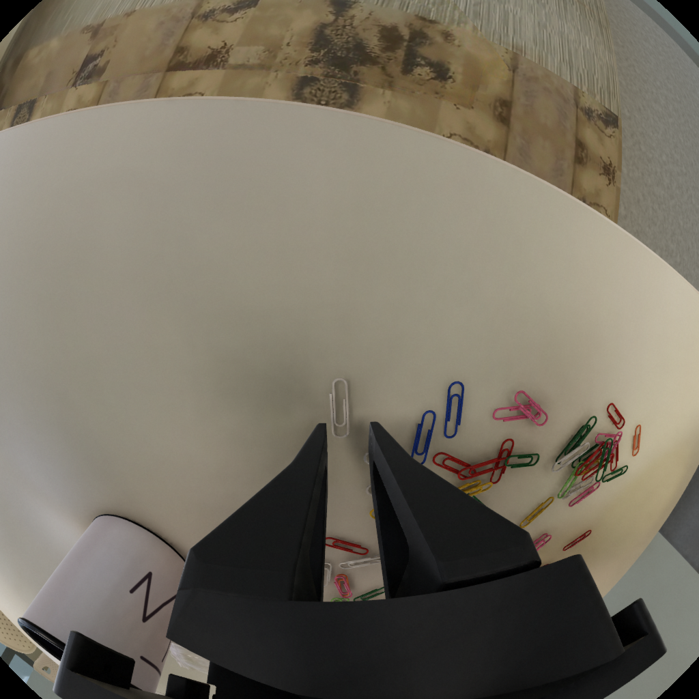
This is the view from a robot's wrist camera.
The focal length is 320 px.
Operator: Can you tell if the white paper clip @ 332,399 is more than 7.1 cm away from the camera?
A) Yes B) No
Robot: A
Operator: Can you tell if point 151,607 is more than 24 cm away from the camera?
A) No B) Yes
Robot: A
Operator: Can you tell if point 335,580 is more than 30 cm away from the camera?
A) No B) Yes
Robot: A
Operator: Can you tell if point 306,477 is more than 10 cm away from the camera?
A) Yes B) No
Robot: B
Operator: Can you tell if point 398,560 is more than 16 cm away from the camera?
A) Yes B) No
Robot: B
